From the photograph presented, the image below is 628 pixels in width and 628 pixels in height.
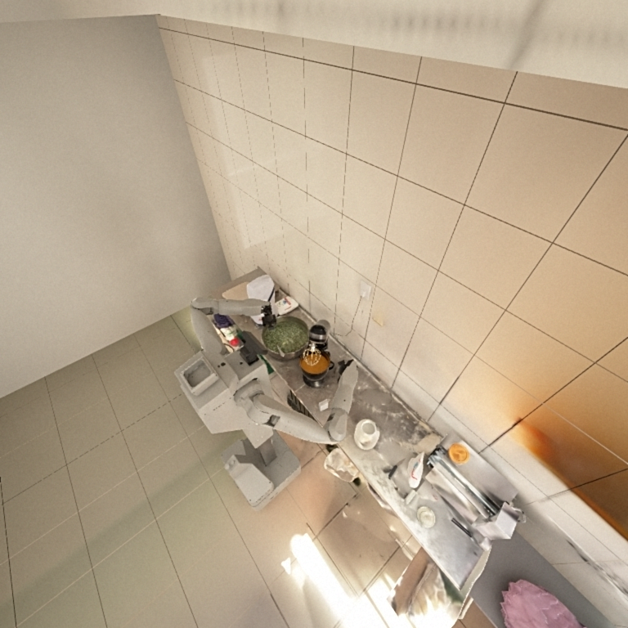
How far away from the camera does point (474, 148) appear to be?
1013mm

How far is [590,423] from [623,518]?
49.1 cm

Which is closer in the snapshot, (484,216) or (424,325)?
(484,216)

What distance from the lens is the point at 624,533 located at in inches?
50.53

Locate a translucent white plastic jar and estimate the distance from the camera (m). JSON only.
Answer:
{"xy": [368, 439], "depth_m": 1.861}

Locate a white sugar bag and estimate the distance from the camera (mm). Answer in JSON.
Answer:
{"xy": [416, 464], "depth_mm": 1779}

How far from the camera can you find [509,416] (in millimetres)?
1467

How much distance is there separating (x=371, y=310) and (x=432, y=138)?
1.051 m

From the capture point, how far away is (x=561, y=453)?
1336 millimetres

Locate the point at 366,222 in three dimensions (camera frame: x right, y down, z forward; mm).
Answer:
(281, -486, 1592)

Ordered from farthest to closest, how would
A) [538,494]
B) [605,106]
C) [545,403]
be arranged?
[538,494] > [545,403] > [605,106]

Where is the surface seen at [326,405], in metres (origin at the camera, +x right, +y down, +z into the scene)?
(0.090, 0.656, 2.130)

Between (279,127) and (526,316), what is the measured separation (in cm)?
164.4

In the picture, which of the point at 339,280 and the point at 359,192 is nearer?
the point at 359,192

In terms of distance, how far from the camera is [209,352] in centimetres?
147.2

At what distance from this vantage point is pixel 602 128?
76.2 centimetres

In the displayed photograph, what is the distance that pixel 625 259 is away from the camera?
2.783 feet

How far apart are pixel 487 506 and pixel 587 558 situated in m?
0.534

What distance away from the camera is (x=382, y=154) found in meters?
1.309
